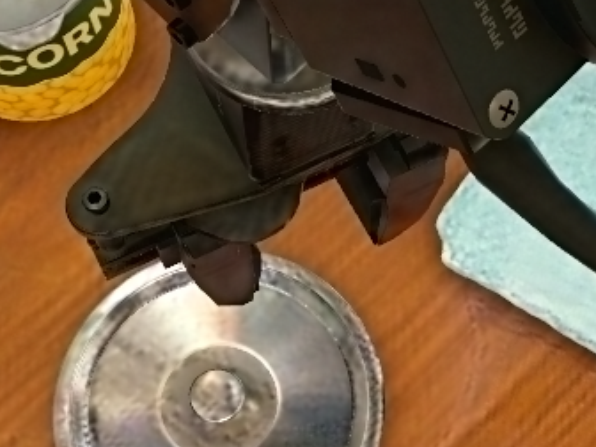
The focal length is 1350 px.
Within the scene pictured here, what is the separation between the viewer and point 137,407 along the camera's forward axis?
0.411 m

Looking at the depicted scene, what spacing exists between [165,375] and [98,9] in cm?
11.3

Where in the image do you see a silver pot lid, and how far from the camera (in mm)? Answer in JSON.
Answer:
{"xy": [222, 392], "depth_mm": 401}

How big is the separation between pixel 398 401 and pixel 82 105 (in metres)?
0.143

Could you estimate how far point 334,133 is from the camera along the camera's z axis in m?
0.277

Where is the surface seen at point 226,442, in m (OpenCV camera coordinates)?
(-0.021, 0.065, 0.404)

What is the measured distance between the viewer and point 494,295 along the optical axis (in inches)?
16.59

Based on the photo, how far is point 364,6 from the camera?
13.1 cm

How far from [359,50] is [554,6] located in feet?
0.073

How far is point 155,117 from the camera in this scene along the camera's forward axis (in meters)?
0.289

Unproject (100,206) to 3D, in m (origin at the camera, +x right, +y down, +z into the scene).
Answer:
(-0.040, -0.003, 0.278)

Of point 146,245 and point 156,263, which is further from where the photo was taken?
point 156,263

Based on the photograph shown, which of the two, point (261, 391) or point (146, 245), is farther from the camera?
point (261, 391)

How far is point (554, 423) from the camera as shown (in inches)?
15.95

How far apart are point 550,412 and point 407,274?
0.204 feet

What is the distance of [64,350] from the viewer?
0.422 metres

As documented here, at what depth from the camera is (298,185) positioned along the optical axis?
0.292 m
